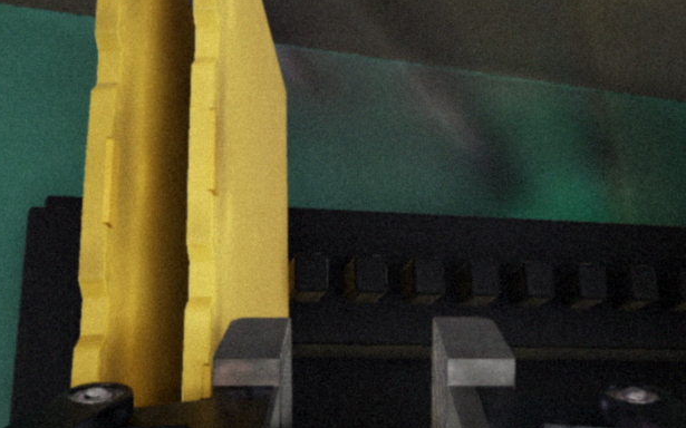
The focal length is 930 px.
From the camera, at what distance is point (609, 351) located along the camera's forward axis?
282 mm

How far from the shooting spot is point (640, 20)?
13.87 inches

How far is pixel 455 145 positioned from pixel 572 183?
44mm

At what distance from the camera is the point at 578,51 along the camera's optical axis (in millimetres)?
341

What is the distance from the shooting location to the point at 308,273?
9.79 inches

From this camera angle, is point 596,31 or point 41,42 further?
point 596,31

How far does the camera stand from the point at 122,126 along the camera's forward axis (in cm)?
15.7

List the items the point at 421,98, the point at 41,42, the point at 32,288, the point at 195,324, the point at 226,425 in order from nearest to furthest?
the point at 226,425
the point at 195,324
the point at 32,288
the point at 41,42
the point at 421,98

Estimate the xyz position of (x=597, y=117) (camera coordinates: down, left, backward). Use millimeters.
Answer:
(-35, -91, -332)

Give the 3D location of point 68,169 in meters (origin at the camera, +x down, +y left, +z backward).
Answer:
(-0.013, 0.083, -0.281)

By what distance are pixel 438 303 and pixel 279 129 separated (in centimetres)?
6.8

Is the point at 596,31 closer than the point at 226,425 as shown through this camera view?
No

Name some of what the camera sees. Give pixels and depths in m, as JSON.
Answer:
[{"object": "yellow board", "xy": [239, 275], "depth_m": 0.175}]

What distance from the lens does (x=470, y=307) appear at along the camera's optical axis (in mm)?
270

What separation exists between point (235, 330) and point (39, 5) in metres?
0.216

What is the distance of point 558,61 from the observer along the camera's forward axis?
0.337 meters

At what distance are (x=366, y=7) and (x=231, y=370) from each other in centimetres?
24.0

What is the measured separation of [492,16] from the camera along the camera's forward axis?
13.28 inches
